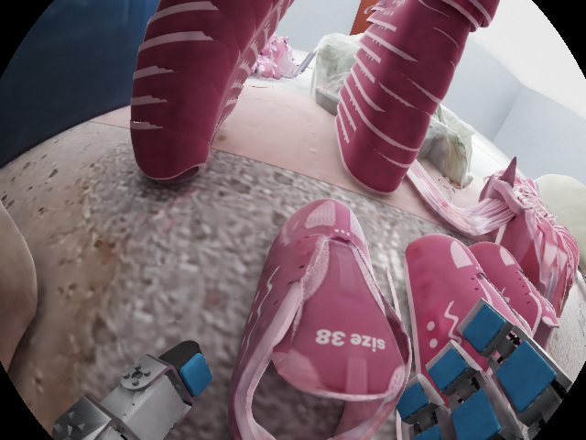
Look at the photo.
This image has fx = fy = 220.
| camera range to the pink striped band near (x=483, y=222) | 13.4 inches |
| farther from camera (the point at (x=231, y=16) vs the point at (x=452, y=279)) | the point at (x=452, y=279) |
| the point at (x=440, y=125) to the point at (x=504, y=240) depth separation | 6.2 inches |
